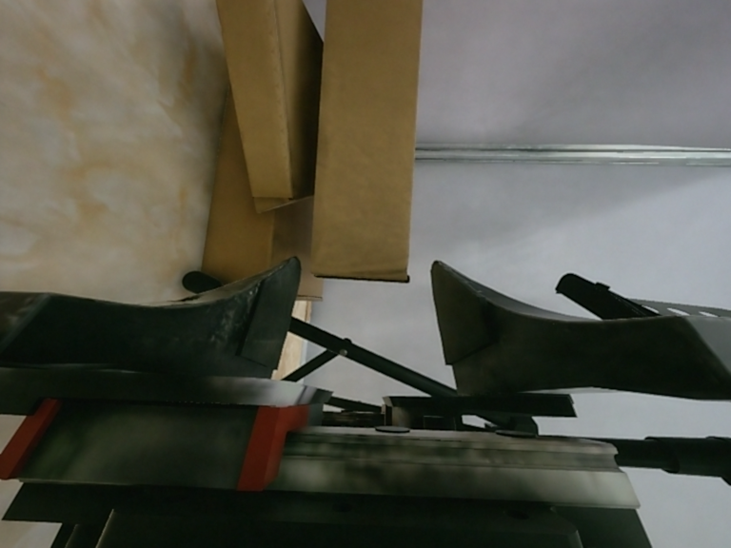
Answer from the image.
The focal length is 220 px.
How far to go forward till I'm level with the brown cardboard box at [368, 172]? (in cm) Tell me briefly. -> Roughly 4.2 cm.
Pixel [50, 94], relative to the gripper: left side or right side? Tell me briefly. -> Left, no doubt.
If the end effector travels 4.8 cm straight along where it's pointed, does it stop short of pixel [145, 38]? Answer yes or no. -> Yes.
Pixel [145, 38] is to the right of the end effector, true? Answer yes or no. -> No.
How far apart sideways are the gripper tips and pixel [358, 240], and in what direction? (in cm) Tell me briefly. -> About 0.5 cm left.
